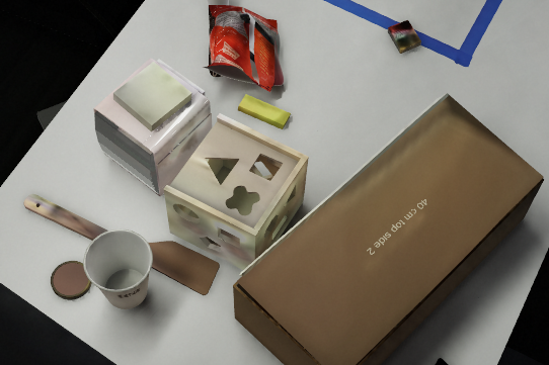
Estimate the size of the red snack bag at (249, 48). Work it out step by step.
True size ≈ 11.2 cm
Opposite edges: (209, 44), (279, 51)
Size in pixels = √((279 − 209)² + (51 − 44)²) = 70 px
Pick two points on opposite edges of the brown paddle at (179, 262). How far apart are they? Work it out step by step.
True size ≈ 5.2 cm
Opposite edges: (172, 278), (188, 247)
Size in pixels = √((188 − 172)² + (278 − 247)²) = 35 px
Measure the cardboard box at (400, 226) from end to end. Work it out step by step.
True size ≈ 43.5 cm
Opposite edges: (274, 355), (493, 133)
Size in pixels = √((493 − 274)² + (355 − 133)²) = 312 px
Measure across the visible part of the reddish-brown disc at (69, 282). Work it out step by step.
True size ≈ 5.8 cm
Opposite edges: (61, 263), (77, 299)
Size in pixels = √((77 − 61)² + (299 − 263)²) = 39 px
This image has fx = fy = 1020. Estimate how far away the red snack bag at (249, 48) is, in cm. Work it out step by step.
Depth = focal length × true size ÷ size in pixels = 1020 × 11.2 ÷ 70 = 163.2 cm
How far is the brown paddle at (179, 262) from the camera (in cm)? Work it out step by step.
Depth = focal length × true size ÷ size in pixels = 1020 × 5.2 ÷ 35 = 151.5 cm
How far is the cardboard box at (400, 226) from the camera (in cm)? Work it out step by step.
Depth = focal length × true size ÷ size in pixels = 1020 × 43.5 ÷ 312 = 142.2 cm
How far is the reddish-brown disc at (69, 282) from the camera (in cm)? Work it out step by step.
Depth = focal length × true size ÷ size in pixels = 1020 × 5.8 ÷ 39 = 151.7 cm
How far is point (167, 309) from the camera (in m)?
1.43
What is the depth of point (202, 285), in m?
1.45
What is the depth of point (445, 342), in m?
1.44
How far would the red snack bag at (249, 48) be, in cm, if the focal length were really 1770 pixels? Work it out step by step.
Depth = focal length × true size ÷ size in pixels = 1770 × 11.2 ÷ 70 = 283.2 cm
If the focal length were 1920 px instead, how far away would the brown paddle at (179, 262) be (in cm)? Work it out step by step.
Depth = focal length × true size ÷ size in pixels = 1920 × 5.2 ÷ 35 = 285.3 cm
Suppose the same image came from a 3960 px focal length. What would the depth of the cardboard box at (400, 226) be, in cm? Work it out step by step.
Depth = focal length × true size ÷ size in pixels = 3960 × 43.5 ÷ 312 = 552.1 cm
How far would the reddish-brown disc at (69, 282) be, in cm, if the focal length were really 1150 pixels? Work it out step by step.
Depth = focal length × true size ÷ size in pixels = 1150 × 5.8 ÷ 39 = 171.0 cm
